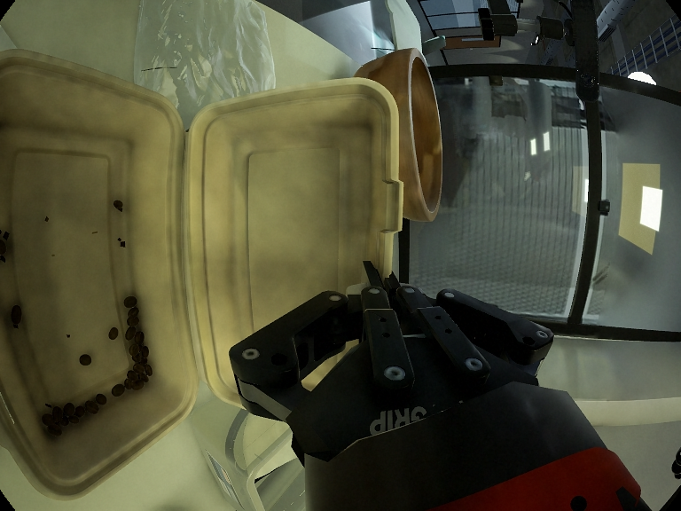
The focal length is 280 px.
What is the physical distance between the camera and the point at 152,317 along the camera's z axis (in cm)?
18.3

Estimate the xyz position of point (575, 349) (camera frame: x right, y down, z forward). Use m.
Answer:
(0.594, 0.236, 0.518)

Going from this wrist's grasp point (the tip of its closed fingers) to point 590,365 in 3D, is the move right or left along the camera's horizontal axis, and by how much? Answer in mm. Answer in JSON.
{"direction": "right", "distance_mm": 565}

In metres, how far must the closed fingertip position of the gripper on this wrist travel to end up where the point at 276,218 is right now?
0.075

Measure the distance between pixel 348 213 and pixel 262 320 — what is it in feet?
0.335

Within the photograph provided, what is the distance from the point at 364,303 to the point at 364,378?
41mm

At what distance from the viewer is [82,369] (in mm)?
126

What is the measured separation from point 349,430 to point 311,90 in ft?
0.533

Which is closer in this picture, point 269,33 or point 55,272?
point 55,272

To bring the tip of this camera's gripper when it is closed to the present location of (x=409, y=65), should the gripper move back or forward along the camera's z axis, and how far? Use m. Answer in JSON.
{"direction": "forward", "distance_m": 0.135}

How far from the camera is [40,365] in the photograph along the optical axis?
0.311 ft

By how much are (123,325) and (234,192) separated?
134 millimetres

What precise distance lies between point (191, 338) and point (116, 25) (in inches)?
10.46

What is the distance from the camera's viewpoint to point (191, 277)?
0.185 meters

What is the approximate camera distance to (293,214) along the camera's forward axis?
0.185 metres

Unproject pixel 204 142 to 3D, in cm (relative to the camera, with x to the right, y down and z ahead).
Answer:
(-9.7, -8.1, 17.7)

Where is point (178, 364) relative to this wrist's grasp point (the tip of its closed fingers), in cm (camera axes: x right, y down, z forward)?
(-14.7, 7.2, 1.2)

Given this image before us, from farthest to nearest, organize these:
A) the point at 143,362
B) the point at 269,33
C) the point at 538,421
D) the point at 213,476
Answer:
the point at 269,33 → the point at 213,476 → the point at 143,362 → the point at 538,421

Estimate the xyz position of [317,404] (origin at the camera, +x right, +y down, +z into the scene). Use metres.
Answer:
(-0.006, 0.041, 0.070)

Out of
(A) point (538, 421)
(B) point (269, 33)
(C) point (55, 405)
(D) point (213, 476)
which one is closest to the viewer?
(A) point (538, 421)

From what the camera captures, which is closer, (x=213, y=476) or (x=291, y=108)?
(x=291, y=108)

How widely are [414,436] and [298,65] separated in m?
0.429

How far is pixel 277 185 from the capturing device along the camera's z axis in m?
0.185

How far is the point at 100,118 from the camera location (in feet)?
0.400

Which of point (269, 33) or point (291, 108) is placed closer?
point (291, 108)

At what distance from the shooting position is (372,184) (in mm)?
169

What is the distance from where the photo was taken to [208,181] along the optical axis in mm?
184
